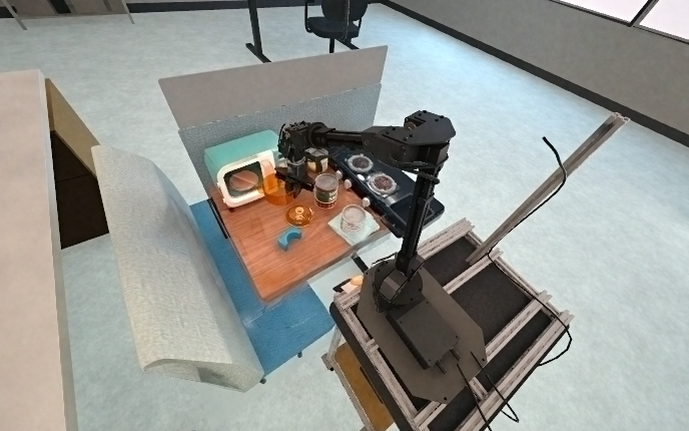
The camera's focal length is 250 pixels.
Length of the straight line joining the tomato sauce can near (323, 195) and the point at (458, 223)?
15.7 inches.
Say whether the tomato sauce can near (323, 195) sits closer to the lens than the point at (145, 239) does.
No.
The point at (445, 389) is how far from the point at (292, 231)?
18.7 inches.
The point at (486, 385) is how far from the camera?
19.9 inches.
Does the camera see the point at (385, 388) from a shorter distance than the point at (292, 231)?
Yes.
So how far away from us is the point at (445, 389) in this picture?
17.4 inches.
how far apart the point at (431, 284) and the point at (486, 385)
8.8 inches.
